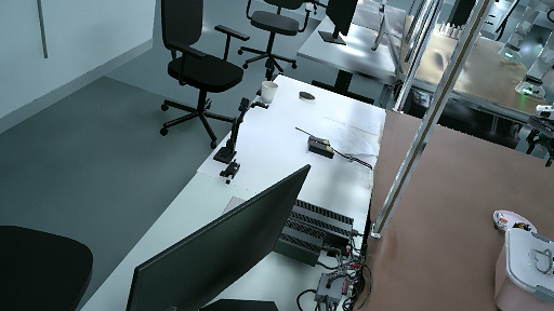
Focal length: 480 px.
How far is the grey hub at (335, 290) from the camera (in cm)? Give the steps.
True size ≈ 9.4 cm
Edge pixels: (317, 287), (347, 292)
Apparent size = √((347 - 317)² + (292 - 287)²) = 30 px
Distance from the camera = focal length · true size / apparent size = 480 · 9.4 / 30 = 150.4 cm
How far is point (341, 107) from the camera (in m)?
2.727
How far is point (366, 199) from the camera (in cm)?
200.1
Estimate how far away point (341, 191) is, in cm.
200.6
